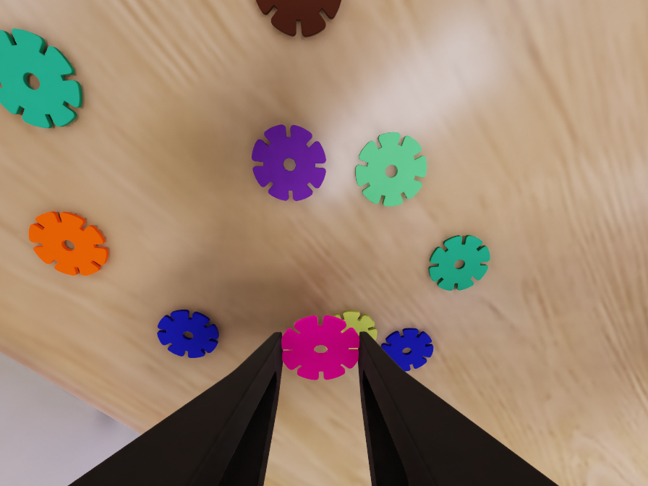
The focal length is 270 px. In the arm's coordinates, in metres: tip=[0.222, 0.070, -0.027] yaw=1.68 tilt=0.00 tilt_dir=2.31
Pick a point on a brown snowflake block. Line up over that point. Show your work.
Brown snowflake block: pixel (304, 4)
Where the gripper would land: (322, 291)
Error right in the picture: about -0.007 m
Error up in the picture: about 0.125 m
Picture right, in the arm's axes = (cos(yaw), sin(yaw)) = (cos(1.68), sin(1.68)) = (-0.109, 0.994)
Picture up, in the arm's axes = (-sin(yaw), cos(yaw)) = (-0.994, -0.109)
Move = error right * picture right + error up * picture up = -0.007 * (-0.109, 0.994) + 0.125 * (-0.994, -0.109) = (-0.123, -0.021) m
Goal = tip + move = (0.222, 0.070) + (-0.123, -0.021) = (0.099, 0.049) m
Length of the move = sqrt((-0.123)^2 + (-0.021)^2) = 0.125 m
Already lined up (within 0.02 m)? 0.125 >= 0.02, so no
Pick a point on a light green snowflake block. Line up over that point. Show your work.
Light green snowflake block: pixel (403, 151)
Where the gripper would land: (322, 291)
Error right in the picture: about 0.035 m
Error up in the picture: about 0.076 m
Picture right, in the arm's axes = (cos(yaw), sin(yaw)) = (cos(1.68), sin(1.68)) = (-0.109, 0.994)
Picture up, in the arm's axes = (-sin(yaw), cos(yaw)) = (-0.994, -0.109)
Move = error right * picture right + error up * picture up = 0.035 * (-0.109, 0.994) + 0.076 * (-0.994, -0.109) = (-0.079, 0.027) m
Goal = tip + move = (0.222, 0.070) + (-0.079, 0.027) = (0.143, 0.097) m
Length of the move = sqrt((-0.079)^2 + 0.027^2) = 0.083 m
Already lined up (within 0.02 m)? 0.083 >= 0.02, so no
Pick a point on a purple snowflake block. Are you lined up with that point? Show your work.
Purple snowflake block: pixel (306, 161)
Where the gripper would land: (322, 291)
Error right in the picture: about -0.007 m
Error up in the picture: about 0.069 m
Picture right, in the arm's axes = (cos(yaw), sin(yaw)) = (cos(1.68), sin(1.68)) = (-0.109, 0.994)
Picture up, in the arm's axes = (-sin(yaw), cos(yaw)) = (-0.994, -0.109)
Move = error right * picture right + error up * picture up = -0.007 * (-0.109, 0.994) + 0.069 * (-0.994, -0.109) = (-0.068, -0.014) m
Goal = tip + move = (0.222, 0.070) + (-0.068, -0.014) = (0.154, 0.056) m
Length of the move = sqrt((-0.068)^2 + (-0.014)^2) = 0.069 m
Lined up (within 0.02 m)? 0.069 >= 0.02, so no
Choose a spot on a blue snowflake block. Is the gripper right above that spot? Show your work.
Blue snowflake block: pixel (198, 324)
Where the gripper would land: (322, 291)
Error right in the picture: about -0.068 m
Error up in the picture: about -0.019 m
Picture right, in the arm's axes = (cos(yaw), sin(yaw)) = (cos(1.68), sin(1.68)) = (-0.109, 0.994)
Picture up, in the arm's axes = (-sin(yaw), cos(yaw)) = (-0.994, -0.109)
Move = error right * picture right + error up * picture up = -0.068 * (-0.109, 0.994) + (-0.019) * (-0.994, -0.109) = (0.026, -0.066) m
Goal = tip + move = (0.222, 0.070) + (0.026, -0.066) = (0.248, 0.004) m
Length of the move = sqrt(0.026^2 + (-0.066)^2) = 0.071 m
Lined up (within 0.02 m)? 0.071 >= 0.02, so no
